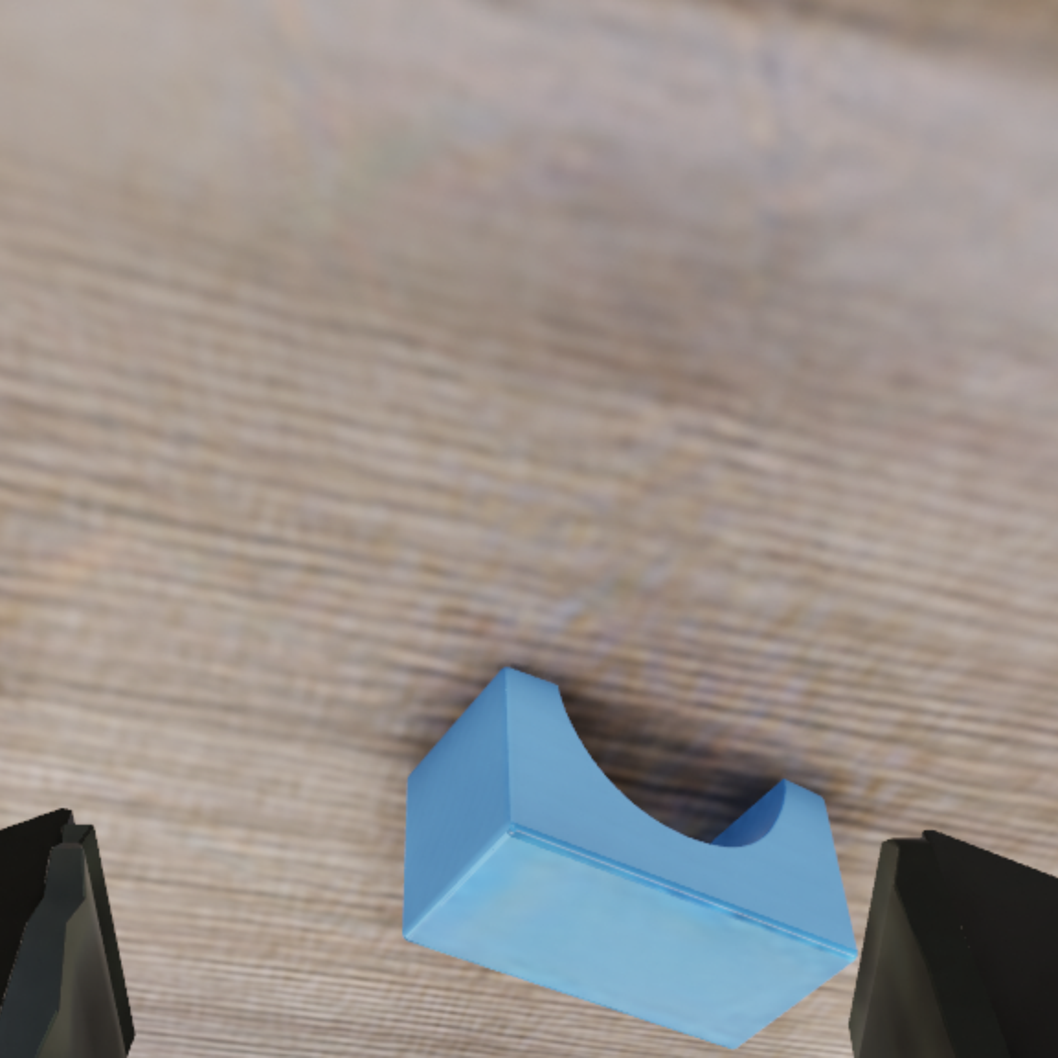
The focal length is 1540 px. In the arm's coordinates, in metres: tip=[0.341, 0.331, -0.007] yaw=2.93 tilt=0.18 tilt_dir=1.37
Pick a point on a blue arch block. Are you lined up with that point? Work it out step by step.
Blue arch block: at (761, 911)
Going straight down, the gripper lands at: (481, 266)
Gap right in the image ≈ 0.039 m
Gap up in the image ≈ -0.087 m
Image right, in the arm's axes = (cos(yaw), sin(yaw)) = (cos(2.93), sin(2.93)) = (-0.978, 0.210)
Image up, in the arm's axes = (-sin(yaw), cos(yaw)) = (-0.210, -0.978)
Move = gap right × image right + gap up × image up = 0.039 × (-0.978, 0.210) + (-0.087) × (-0.210, -0.978) = (-0.020, 0.093) m
Target = tip + move = (0.341, 0.331) + (-0.020, 0.093) = (0.321, 0.424) m
Length of the move = √((-0.020)² + 0.093²) = 0.095 m
Lined up (within 0.02 m)? 0.095 ≥ 0.02, so no
